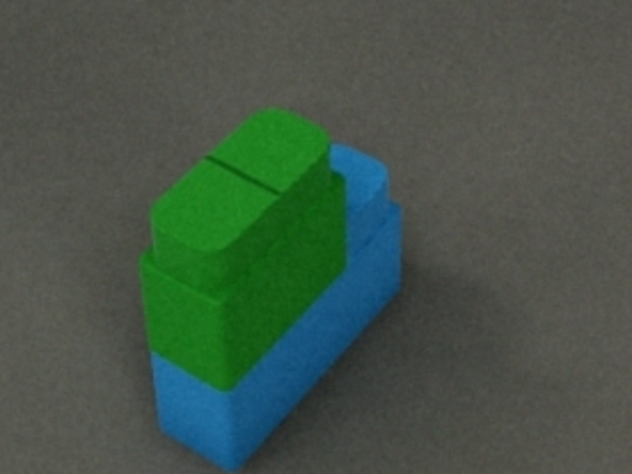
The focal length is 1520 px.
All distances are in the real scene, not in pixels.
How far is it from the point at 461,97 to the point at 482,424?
15.5 cm

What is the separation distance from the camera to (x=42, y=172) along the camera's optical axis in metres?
0.559

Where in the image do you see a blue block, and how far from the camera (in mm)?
[362,298], 494 mm

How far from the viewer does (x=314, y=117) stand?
1.895 feet

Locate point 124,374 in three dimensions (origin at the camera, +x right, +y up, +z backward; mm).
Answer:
(-62, -44, -494)

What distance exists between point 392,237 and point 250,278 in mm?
85

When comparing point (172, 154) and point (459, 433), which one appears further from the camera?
point (172, 154)

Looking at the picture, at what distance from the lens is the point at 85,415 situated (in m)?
0.483

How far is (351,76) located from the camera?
1.949ft

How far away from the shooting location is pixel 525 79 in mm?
592

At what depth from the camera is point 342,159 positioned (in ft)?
1.581

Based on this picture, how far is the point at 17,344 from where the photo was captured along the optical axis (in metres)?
0.503

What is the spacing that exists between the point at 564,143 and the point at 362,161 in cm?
11.6

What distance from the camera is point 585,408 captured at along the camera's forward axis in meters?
0.482

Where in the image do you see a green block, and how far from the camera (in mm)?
(200, 266), 408 mm

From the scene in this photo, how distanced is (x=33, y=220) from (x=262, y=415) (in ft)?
0.421

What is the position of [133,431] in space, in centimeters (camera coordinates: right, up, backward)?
(-5.7, -6.0, -47.8)

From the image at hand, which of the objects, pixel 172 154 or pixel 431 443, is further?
pixel 172 154

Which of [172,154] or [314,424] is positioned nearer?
[314,424]
